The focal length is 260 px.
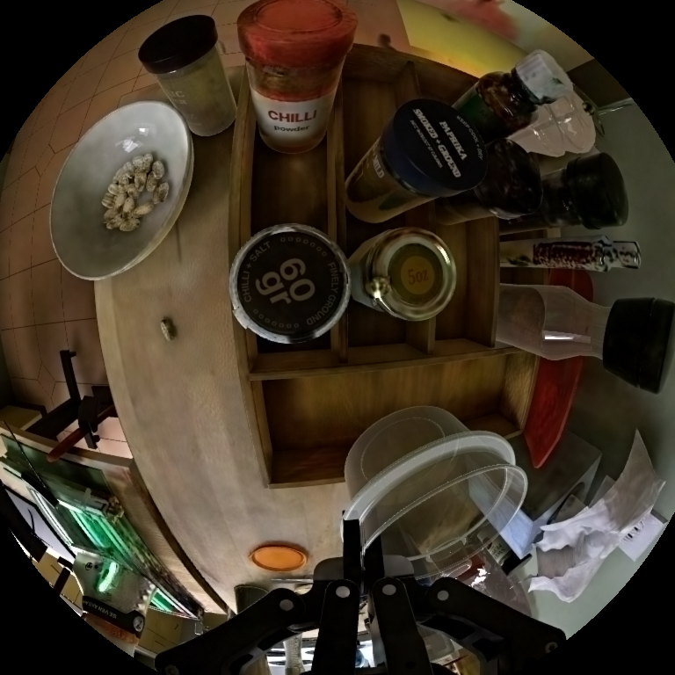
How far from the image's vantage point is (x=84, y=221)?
0.134 m

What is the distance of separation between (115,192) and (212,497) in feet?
1.054

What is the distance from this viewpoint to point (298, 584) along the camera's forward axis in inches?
11.72

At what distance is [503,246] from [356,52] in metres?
0.208

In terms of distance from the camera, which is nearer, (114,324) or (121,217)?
(121,217)

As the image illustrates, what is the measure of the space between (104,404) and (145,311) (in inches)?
51.40

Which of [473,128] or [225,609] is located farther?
[225,609]

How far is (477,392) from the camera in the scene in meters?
0.243

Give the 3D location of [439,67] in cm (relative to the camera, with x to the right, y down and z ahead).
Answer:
(8.8, -23.2, 12.5)

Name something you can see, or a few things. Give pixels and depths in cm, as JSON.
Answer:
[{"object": "clear food storage container", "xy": [413, 479], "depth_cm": 8.7}, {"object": "white bowl", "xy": [116, 255], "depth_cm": 15.0}, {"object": "white paper tissue", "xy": [563, 523], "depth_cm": 11.6}]

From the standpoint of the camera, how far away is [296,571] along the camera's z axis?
286mm

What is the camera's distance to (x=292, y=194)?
17.6 cm

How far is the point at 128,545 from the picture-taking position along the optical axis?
0.798 feet

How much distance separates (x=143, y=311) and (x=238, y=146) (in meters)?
0.155

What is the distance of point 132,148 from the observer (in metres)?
0.132

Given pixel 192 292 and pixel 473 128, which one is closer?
pixel 473 128

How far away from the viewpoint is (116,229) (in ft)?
0.504

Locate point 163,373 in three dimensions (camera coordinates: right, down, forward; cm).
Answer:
(-15.5, 3.2, 19.7)
